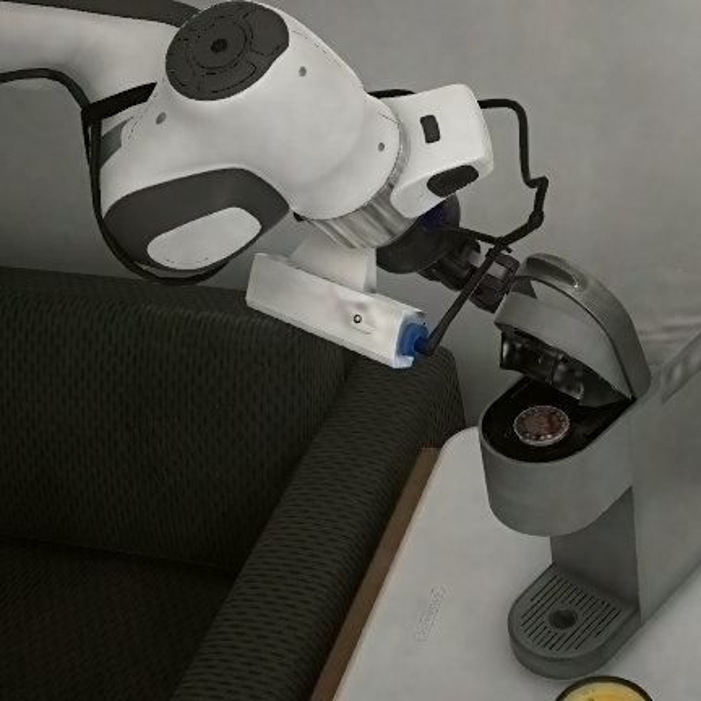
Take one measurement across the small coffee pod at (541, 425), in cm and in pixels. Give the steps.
Actual span ~ 4.5 cm
Opposite edges: (514, 425), (567, 425)
Apparent span = 567 - 514 = 53 px
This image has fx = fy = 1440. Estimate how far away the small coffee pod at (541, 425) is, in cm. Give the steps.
Depth = focal length * actual span / apparent span = 1440 * 4.5 / 53 = 122.3 cm
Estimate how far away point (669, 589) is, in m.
1.399
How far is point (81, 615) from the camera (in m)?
1.783
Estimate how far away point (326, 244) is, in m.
0.938
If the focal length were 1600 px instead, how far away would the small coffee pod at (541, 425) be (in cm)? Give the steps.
Depth = focal length * actual span / apparent span = 1600 * 4.5 / 53 = 135.8 cm
